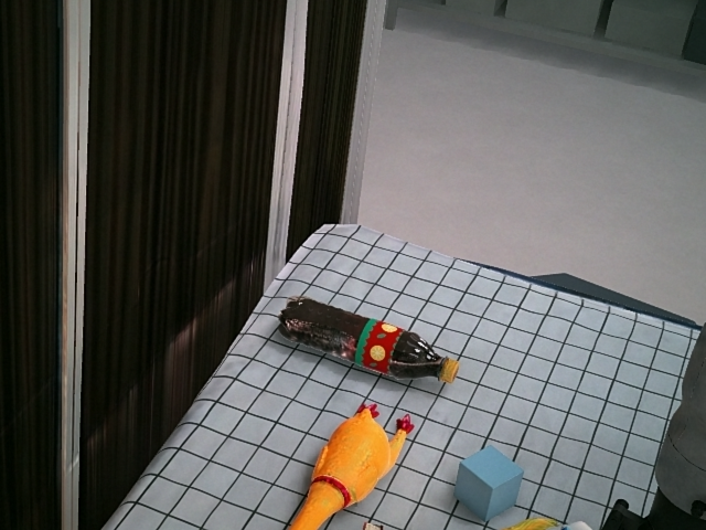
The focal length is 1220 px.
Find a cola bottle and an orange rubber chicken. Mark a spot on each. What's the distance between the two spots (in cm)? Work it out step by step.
Cola bottle: at (322, 318), depth ≈ 149.5 cm
Orange rubber chicken: at (344, 452), depth ≈ 129.0 cm
Offset in the image plane ≈ 13.5 cm
Depth offset = 149.5 − 129.0 = 20.5 cm
Straight-line distance = √(offset in the image plane² + depth offset²) = √(13.5² + 20.5²) = 24.5 cm
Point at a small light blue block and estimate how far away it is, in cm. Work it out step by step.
Pixel: (494, 474)
Edges: (467, 507), (508, 458)
Span in the image = √((508 − 467)² + (507 − 458)²) = 64 px
True span ≈ 6.9 cm
Depth = focal length × true span ÷ span in the image = 1220 × 6.9 ÷ 64 = 131.5 cm
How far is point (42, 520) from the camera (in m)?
1.69
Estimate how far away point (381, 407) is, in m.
1.45
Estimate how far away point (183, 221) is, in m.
1.74
